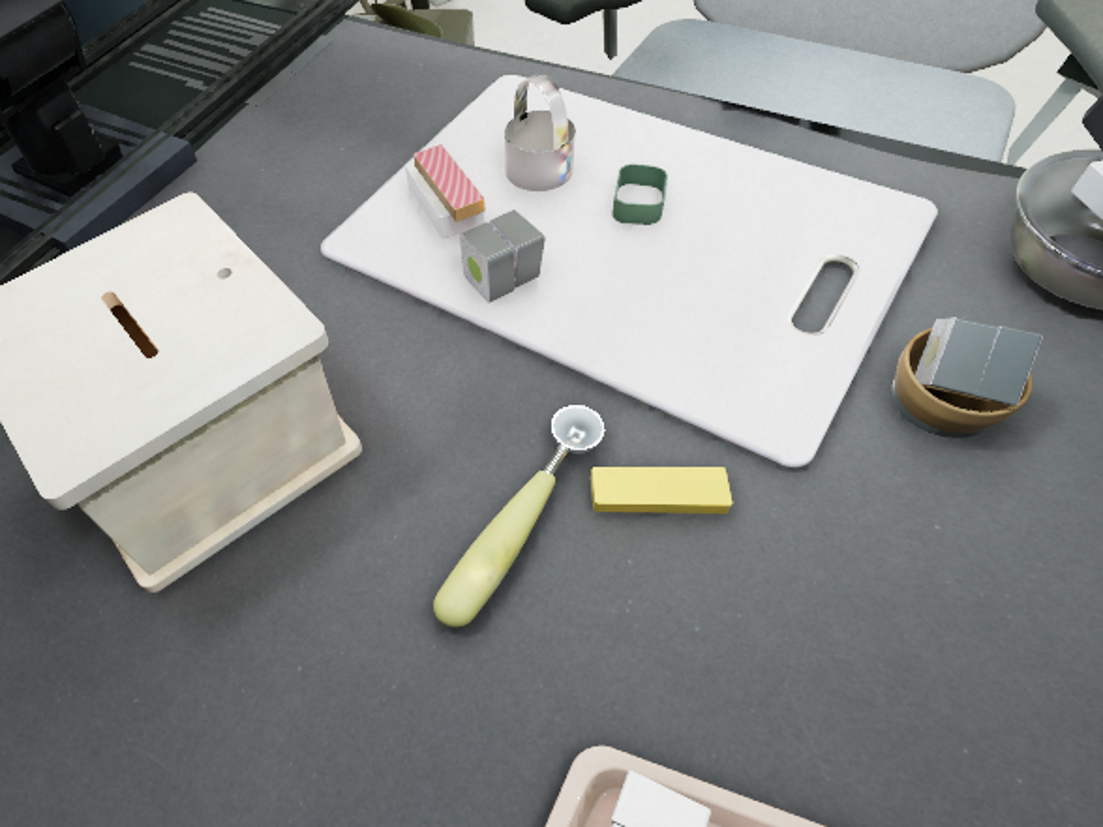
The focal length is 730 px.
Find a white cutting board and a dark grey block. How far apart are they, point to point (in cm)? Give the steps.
White cutting board: pixel (653, 329), depth: about 47.9 cm
Dark grey block: pixel (995, 383), depth: about 39.3 cm
Offset across the image: about 16.6 cm
Depth offset = 47.9 - 39.3 = 8.6 cm
Straight-line distance = sqrt(offset across the image^2 + depth offset^2) = sqrt(16.6^2 + 8.6^2) = 18.7 cm
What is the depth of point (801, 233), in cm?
51.7
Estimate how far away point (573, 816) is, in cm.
32.0
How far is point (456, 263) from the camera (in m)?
0.528
